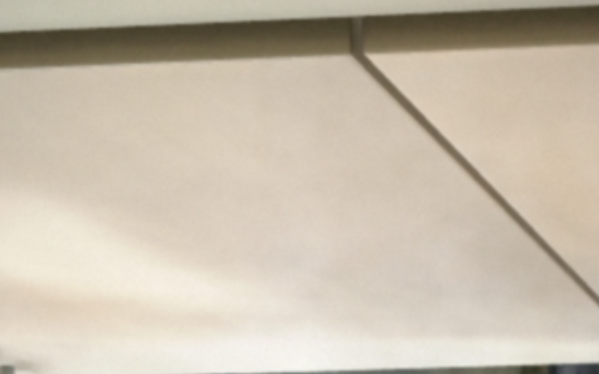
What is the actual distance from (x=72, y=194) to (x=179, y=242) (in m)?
0.141

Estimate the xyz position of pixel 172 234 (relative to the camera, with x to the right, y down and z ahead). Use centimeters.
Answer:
(-4.8, 1.8, 163.6)

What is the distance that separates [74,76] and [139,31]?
0.029 m

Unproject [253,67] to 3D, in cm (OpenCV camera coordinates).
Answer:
(-1.4, -3.5, 126.6)

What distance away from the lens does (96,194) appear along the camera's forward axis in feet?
5.009

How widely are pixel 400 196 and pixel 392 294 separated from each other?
0.302 m

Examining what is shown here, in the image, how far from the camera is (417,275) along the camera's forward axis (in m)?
1.775

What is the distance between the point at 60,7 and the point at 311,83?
0.341 ft

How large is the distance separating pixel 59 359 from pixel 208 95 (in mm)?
791

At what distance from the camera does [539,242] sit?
66.36 inches

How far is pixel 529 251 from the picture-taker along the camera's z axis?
1701 mm

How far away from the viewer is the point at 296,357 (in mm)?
2099

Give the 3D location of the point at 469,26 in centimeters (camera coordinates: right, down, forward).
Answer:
(4.9, -4.6, 124.3)

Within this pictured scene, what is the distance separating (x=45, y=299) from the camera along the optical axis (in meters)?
1.842

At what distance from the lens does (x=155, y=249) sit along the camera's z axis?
1681 mm

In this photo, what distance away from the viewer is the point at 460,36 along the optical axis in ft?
4.077

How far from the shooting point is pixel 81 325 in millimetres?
1943
